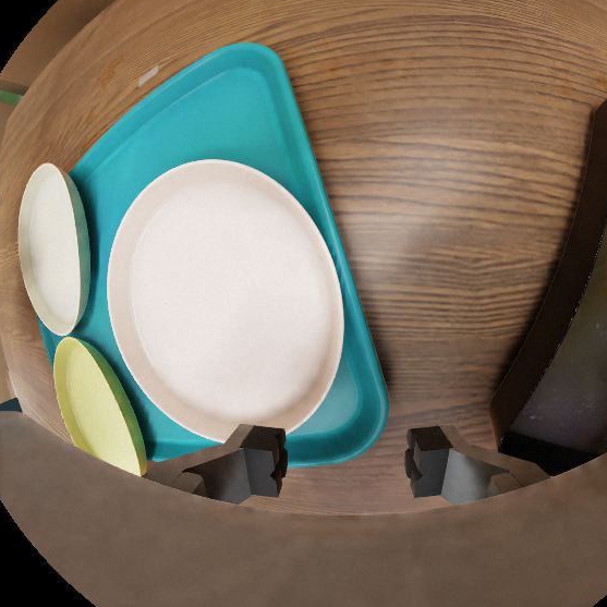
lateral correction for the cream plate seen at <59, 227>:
left
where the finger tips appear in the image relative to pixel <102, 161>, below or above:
below
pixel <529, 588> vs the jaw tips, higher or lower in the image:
lower
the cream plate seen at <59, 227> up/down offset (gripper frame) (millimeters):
116 up
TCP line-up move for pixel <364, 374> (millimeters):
10 to the right and 4 up
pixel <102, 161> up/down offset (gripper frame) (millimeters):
171 up
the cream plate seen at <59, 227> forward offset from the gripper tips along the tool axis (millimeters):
92
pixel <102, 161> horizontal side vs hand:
left
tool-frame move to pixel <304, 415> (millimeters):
24 to the left, 21 down and 67 forward
